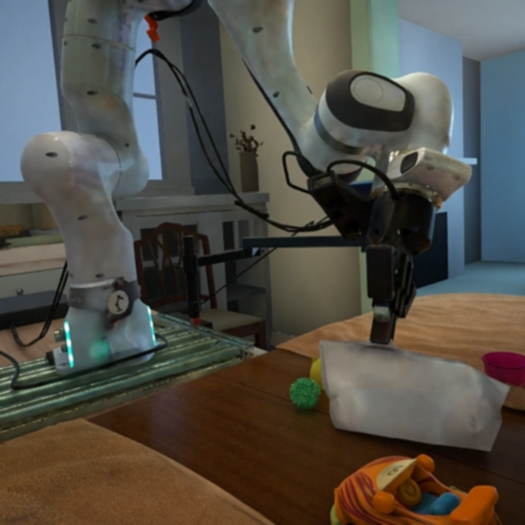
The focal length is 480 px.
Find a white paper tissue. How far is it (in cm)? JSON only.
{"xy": [386, 399], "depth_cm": 51.4}
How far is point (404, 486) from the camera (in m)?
0.352
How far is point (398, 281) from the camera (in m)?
0.538
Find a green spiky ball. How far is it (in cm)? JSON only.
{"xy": [304, 386], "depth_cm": 60.3}
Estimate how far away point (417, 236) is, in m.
0.550
